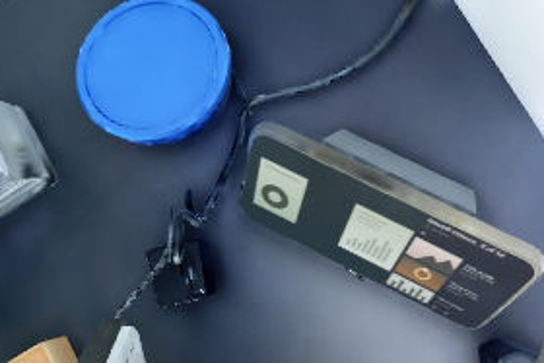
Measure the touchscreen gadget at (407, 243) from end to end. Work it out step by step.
Physical size ≈ 16.0 cm
Endpoints: (245, 165), (518, 296)
Size in the image = √((518 - 245)² + (296 - 165)²) = 303 px
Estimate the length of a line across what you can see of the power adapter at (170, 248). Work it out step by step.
Physical size ≈ 3.9 cm
Endpoints: (146, 254), (209, 240)
Size in the image = √((209 - 146)² + (254 - 240)²) = 65 px
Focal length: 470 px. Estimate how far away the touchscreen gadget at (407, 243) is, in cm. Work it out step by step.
Distance from the camera = focal length · physical size / size in the image = 470 · 16.0 / 303 = 24.8 cm
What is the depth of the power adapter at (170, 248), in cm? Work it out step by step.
Distance from the camera = focal length · physical size / size in the image = 470 · 3.9 / 65 = 28.2 cm
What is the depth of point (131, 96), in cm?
29.3
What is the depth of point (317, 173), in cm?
24.3
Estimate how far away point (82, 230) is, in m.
0.324
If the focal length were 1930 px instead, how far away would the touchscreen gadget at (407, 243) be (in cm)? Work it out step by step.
Distance from the camera = focal length · physical size / size in the image = 1930 · 16.0 / 303 = 101.9 cm
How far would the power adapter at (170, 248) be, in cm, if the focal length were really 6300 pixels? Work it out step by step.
Distance from the camera = focal length · physical size / size in the image = 6300 · 3.9 / 65 = 378.0 cm
